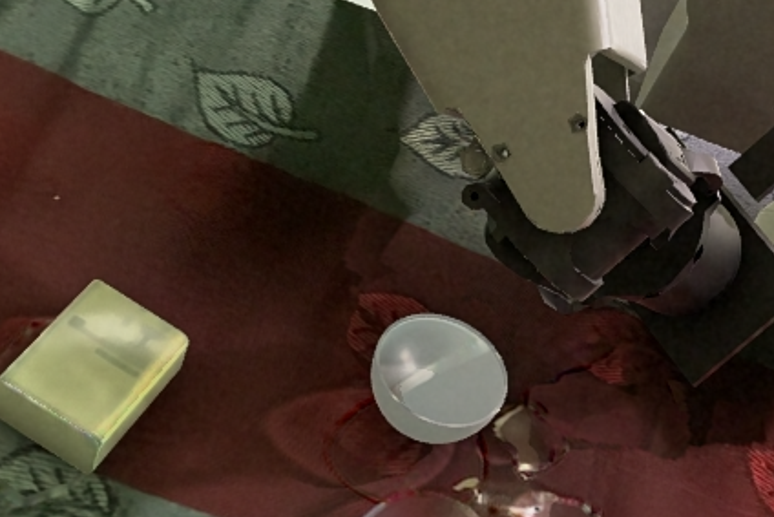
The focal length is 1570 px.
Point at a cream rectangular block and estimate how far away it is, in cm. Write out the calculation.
Location: (79, 368)
Endpoints: (33, 439), (144, 308)
Span in the image = sqrt((144 - 33)^2 + (439 - 308)^2) = 172 px
True span ≈ 7.0 cm
Depth = focal length * true span / span in the image = 1570 * 7.0 / 172 = 63.9 cm
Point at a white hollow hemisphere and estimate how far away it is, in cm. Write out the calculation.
Location: (433, 393)
Endpoints: (387, 329), (483, 425)
Span in the image = sqrt((483 - 387)^2 + (425 - 329)^2) = 136 px
True span ≈ 6.0 cm
Depth = focal length * true span / span in the image = 1570 * 6.0 / 136 = 69.3 cm
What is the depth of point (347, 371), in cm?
69.8
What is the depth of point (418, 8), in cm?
56.8
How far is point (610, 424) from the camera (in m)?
0.733
